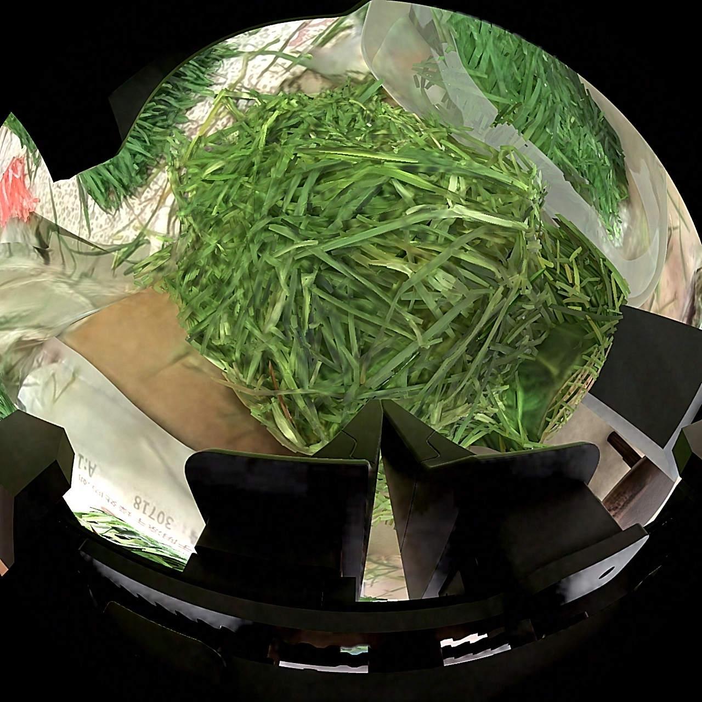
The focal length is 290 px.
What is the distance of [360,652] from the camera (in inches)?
27.03

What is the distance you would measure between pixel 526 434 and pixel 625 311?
23.0 centimetres

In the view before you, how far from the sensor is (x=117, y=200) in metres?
0.329

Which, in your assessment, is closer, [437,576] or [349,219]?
[437,576]

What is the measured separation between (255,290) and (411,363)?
0.141m

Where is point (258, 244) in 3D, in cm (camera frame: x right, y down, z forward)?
(-7.8, -9.0, 22.1)

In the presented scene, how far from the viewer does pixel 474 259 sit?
0.181 m

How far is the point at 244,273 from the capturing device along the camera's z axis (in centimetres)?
23.3

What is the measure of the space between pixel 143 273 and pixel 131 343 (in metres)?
0.084

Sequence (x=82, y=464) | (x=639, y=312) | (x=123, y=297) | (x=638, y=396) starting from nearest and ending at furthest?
(x=82, y=464) → (x=638, y=396) → (x=639, y=312) → (x=123, y=297)

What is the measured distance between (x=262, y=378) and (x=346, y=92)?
0.394m

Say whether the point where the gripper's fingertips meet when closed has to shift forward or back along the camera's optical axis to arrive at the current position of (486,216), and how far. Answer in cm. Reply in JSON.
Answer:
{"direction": "forward", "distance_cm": 5.9}

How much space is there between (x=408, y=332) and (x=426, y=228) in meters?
0.077

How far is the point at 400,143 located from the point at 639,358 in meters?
0.362

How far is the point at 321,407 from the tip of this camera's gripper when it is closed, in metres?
0.166

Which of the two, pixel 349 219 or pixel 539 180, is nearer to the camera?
pixel 349 219

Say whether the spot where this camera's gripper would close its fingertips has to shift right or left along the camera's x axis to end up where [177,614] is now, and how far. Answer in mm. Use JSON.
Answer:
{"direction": "left", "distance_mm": 39}

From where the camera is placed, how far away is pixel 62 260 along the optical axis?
34.9 cm

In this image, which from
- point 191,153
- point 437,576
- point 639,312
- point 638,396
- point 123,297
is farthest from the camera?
point 123,297

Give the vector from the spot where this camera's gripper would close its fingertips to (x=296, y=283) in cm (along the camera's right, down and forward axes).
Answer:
(-5.3, -7.6, 10.2)

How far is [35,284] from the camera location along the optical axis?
0.223m

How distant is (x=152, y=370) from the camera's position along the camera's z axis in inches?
10.31

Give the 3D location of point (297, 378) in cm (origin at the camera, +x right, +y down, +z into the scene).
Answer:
(-4.6, 2.4, 24.3)

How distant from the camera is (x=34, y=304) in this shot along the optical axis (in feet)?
0.641

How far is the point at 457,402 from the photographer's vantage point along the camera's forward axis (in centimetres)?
25.4

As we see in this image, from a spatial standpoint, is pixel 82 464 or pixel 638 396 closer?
pixel 82 464

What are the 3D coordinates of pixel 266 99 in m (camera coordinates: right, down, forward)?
(-0.118, -0.353, 0.281)
